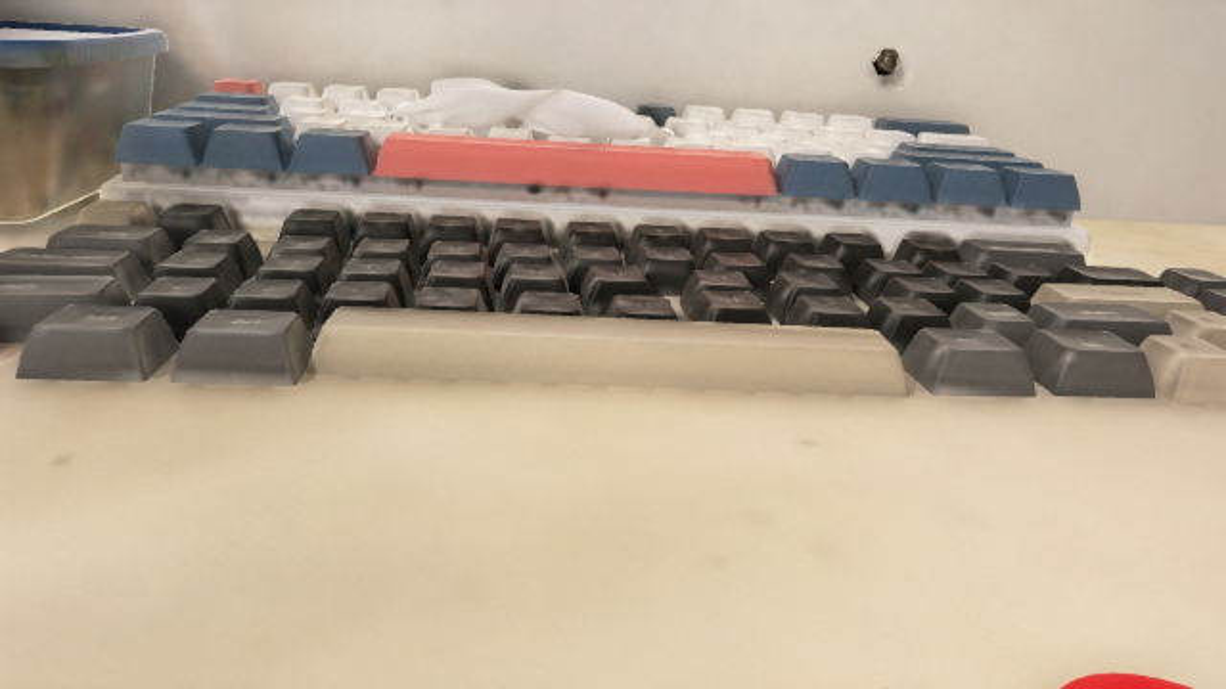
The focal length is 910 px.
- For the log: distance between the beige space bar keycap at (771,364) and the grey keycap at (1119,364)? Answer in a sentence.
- I get 0.075 m.
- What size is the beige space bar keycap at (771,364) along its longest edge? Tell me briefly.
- Best guess, 0.115 m.
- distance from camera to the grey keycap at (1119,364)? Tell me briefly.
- Estimated at 0.190 m.
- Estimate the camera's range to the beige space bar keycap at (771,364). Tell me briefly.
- 0.181 m from the camera.
